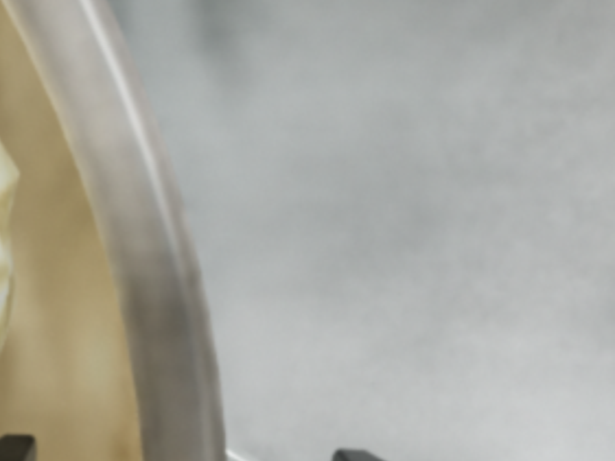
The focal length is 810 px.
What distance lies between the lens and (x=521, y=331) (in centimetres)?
16.5

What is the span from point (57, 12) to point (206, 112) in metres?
0.086

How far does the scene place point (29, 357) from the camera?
0.488 ft

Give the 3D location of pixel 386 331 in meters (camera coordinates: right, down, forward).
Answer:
(0.015, 0.020, 0.166)

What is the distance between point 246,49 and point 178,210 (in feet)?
0.281

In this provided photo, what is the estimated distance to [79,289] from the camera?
137 mm

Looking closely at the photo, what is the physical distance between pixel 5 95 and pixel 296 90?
0.054 m

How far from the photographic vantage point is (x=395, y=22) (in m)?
0.154

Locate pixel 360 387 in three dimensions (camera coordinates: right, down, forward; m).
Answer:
(0.010, 0.032, 0.169)

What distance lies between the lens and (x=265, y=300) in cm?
16.5

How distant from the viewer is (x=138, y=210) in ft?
0.245

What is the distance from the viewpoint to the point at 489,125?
0.158m

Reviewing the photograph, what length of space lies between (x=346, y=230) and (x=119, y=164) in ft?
0.301

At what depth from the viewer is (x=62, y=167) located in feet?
0.429

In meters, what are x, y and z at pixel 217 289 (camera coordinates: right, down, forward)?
(-0.019, 0.012, 0.165)

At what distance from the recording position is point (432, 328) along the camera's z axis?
16.6 centimetres
